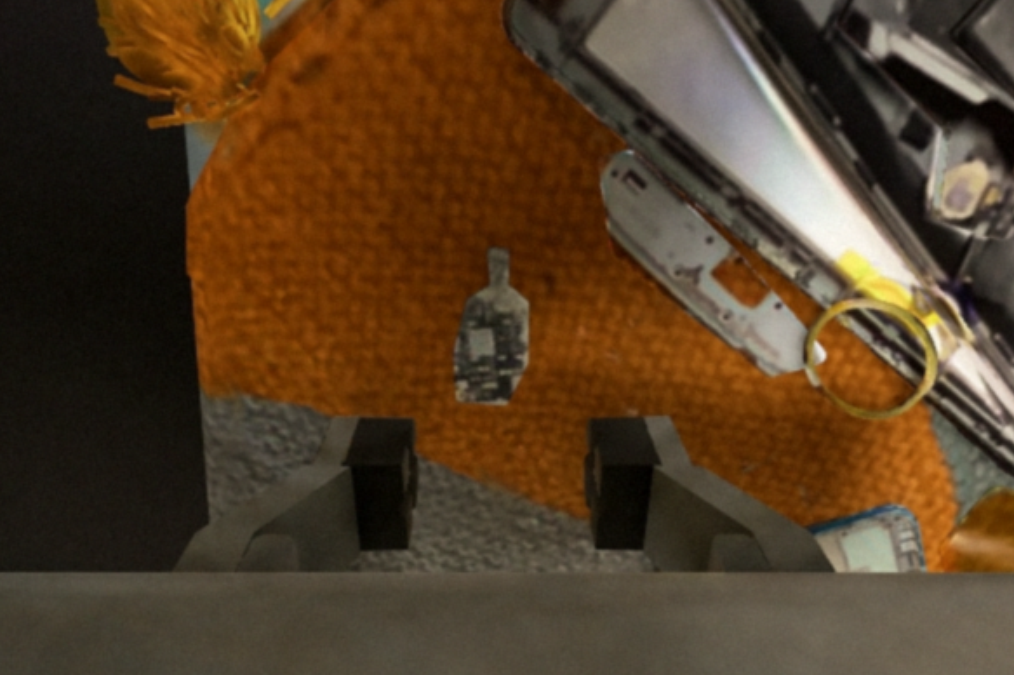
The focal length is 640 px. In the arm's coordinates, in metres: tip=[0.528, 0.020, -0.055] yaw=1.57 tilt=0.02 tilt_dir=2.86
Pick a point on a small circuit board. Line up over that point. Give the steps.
Small circuit board: at (482, 378)
Going straight down, the gripper lands at: (499, 381)
Offset right in the image ≈ -0.004 m
Offset up in the image ≈ 0.001 m
Image right, in the arm's axes = (cos(yaw), sin(yaw)) = (cos(1.57), sin(1.57)) = (0.001, 1.000)
Image up, in the arm's axes = (-sin(yaw), cos(yaw)) = (-1.000, 0.001)
Move = offset right * image right + offset up * image up = -0.004 * (0.001, 1.000) + 0.001 * (-1.000, 0.001) = (-0.001, -0.004) m
Goal = tip + move = (0.528, 0.020) + (-0.001, -0.004) = (0.527, 0.016) m
Distance to move = sqrt((-0.001)^2 + (-0.004)^2) = 0.004 m
Lined up before moving (within 0.02 m)? 0.004 < 0.02, so yes
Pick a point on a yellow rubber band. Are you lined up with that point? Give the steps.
Yellow rubber band: at (922, 333)
Going straight down, the gripper lands at: (499, 381)
Offset right in the image ≈ 0.086 m
Offset up in the image ≈ 0.016 m
Image right, in the arm's axes = (cos(yaw), sin(yaw)) = (cos(1.57), sin(1.57)) = (0.001, 1.000)
Image up, in the arm's axes = (-sin(yaw), cos(yaw)) = (-1.000, 0.001)
Move = offset right * image right + offset up * image up = 0.086 * (0.001, 1.000) + 0.016 * (-1.000, 0.001) = (-0.016, 0.086) m
Goal = tip + move = (0.528, 0.020) + (-0.016, 0.086) = (0.512, 0.106) m
Distance to move = sqrt((-0.016)^2 + 0.086^2) = 0.087 m
Lined up (within 0.02 m)? 0.087 >= 0.02, so no
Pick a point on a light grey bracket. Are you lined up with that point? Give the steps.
Light grey bracket: at (689, 274)
Going straight down, the gripper lands at: (499, 381)
Offset right in the image ≈ 0.040 m
Offset up in the image ≈ 0.026 m
Image right, in the arm's axes = (cos(yaw), sin(yaw)) = (cos(1.57), sin(1.57)) = (0.001, 1.000)
Image up, in the arm's axes = (-sin(yaw), cos(yaw)) = (-1.000, 0.001)
Move = offset right * image right + offset up * image up = 0.040 * (0.001, 1.000) + 0.026 * (-1.000, 0.001) = (-0.026, 0.040) m
Goal = tip + move = (0.528, 0.020) + (-0.026, 0.040) = (0.502, 0.060) m
Distance to move = sqrt((-0.026)^2 + 0.040^2) = 0.048 m
Lined up (within 0.02 m)? 0.048 >= 0.02, so no
